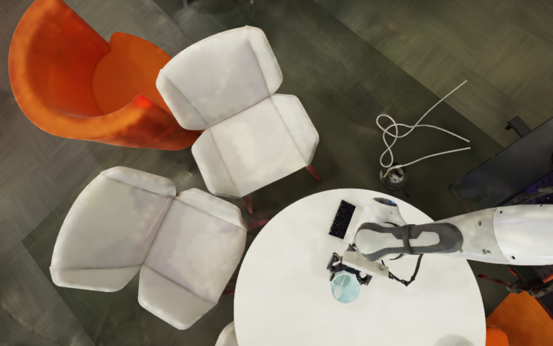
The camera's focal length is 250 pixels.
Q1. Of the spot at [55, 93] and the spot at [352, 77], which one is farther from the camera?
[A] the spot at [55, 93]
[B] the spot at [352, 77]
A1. [B] the spot at [352, 77]

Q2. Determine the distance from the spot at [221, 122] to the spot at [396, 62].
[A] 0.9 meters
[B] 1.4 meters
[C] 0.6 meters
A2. [B] 1.4 meters

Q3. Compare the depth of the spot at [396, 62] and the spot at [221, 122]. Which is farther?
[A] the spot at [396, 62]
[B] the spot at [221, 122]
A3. [A] the spot at [396, 62]

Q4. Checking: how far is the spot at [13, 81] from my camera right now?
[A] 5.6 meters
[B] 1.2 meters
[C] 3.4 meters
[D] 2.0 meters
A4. [B] 1.2 meters

